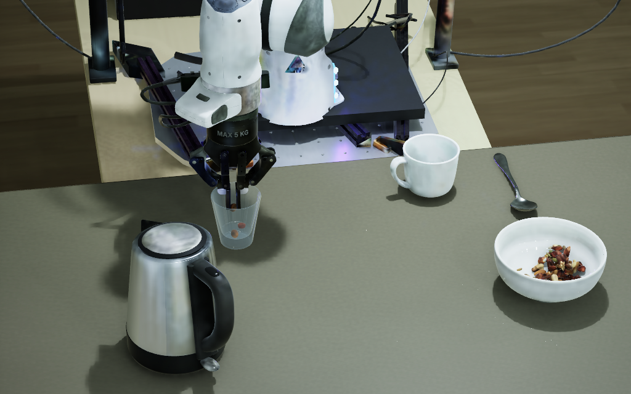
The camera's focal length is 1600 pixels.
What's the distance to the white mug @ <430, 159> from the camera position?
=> 2.60m.
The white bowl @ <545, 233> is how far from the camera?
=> 2.40m.
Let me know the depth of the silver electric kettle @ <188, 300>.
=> 2.13m.
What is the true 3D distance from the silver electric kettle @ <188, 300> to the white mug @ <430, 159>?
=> 0.62m.
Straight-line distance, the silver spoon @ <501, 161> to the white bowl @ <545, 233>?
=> 0.27m.
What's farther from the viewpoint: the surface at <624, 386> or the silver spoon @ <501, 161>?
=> The silver spoon @ <501, 161>.
